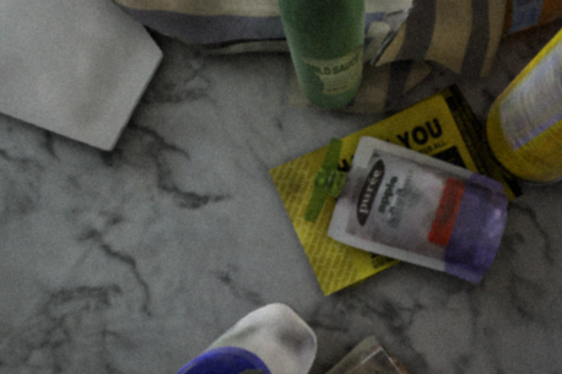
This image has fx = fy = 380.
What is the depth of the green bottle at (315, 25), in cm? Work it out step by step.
Real size ≈ 4.5 cm
Opposite edges: (283, 25), (364, 25)
Apparent size = 364 − 283 = 81 px
Depth = focal length × real size / apparent size = 380 × 4.5 / 81 = 21.1 cm
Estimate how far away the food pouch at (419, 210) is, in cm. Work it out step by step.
Real size ≈ 11.1 cm
Opposite edges: (343, 185), (501, 237)
Apparent size = √((501 − 343)² + (237 − 185)²) = 166 px
Depth = focal length × real size / apparent size = 380 × 11.1 / 166 = 25.4 cm
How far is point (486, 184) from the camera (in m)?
0.271
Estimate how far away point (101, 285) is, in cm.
27.5
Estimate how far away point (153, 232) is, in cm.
28.1
